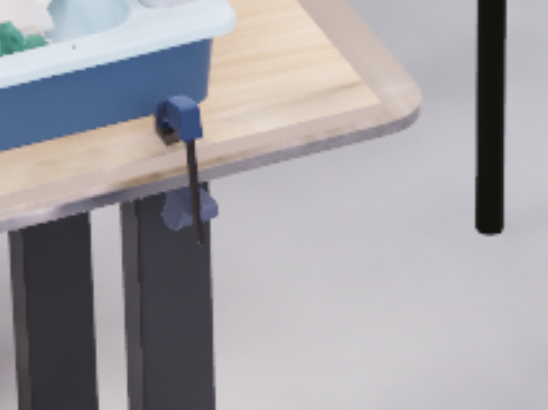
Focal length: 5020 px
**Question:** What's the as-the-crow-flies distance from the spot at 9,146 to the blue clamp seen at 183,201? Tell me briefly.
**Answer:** Roughly 0.14 m in a straight line.

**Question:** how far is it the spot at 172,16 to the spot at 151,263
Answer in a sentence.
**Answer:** It's about 0.24 m.

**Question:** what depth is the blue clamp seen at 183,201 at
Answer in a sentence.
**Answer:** Its depth is about 3.71 m.

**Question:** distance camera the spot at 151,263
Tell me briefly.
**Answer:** Maybe 3.84 m.

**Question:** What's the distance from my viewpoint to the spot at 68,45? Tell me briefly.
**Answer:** 3.66 m from the camera.

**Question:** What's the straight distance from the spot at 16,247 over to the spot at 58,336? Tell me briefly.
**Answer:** Roughly 0.09 m in a straight line.

